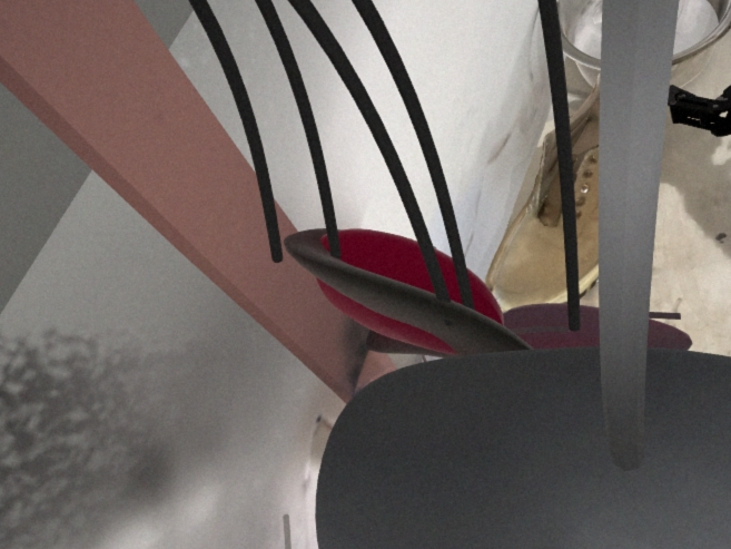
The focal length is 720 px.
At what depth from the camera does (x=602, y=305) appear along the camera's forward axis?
8.48 inches

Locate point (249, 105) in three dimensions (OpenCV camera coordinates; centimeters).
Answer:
(-5.7, -8.3, 36.0)

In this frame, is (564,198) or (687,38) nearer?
(564,198)

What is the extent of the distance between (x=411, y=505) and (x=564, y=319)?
17.4 centimetres

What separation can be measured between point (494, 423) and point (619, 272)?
136mm

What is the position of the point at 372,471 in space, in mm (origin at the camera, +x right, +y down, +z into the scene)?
(3, 94, 343)

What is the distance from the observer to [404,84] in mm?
312

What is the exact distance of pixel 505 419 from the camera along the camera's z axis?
1.032ft

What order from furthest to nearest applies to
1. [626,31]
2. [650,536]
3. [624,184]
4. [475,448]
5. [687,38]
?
[687,38] > [475,448] > [650,536] > [624,184] > [626,31]

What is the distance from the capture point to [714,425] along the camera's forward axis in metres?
0.290

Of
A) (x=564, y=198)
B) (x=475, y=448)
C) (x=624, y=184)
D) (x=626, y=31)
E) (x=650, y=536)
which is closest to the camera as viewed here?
(x=626, y=31)

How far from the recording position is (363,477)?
0.346 m

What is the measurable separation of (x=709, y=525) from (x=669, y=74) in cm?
20.6

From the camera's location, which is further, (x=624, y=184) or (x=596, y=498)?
(x=596, y=498)

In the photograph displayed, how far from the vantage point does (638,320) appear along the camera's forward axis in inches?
8.38

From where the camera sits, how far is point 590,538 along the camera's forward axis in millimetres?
293

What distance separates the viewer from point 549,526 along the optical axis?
0.298 metres

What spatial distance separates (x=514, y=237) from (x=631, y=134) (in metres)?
0.595

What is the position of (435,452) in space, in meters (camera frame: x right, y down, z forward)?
(0.032, 0.081, 0.324)

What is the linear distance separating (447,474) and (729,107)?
1.363 ft

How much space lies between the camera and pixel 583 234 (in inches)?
28.70

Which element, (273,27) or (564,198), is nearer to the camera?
(273,27)

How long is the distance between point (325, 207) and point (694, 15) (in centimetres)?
64.0
